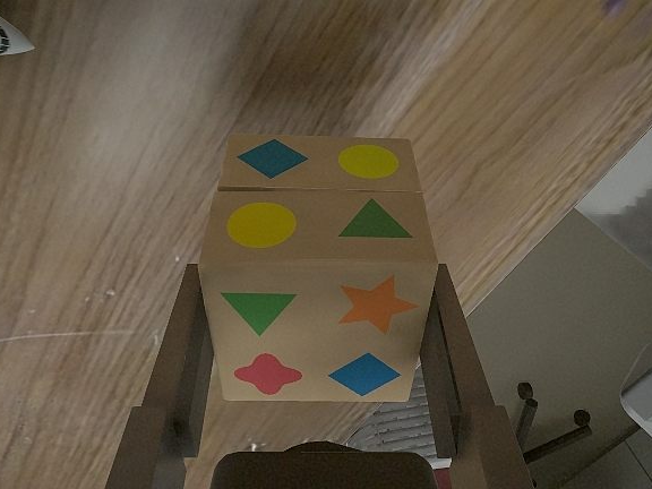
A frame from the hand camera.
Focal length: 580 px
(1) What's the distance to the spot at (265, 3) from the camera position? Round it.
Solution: 7 inches
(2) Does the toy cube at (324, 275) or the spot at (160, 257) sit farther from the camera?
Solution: the spot at (160, 257)
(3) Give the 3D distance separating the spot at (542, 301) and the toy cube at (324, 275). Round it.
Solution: 68 inches
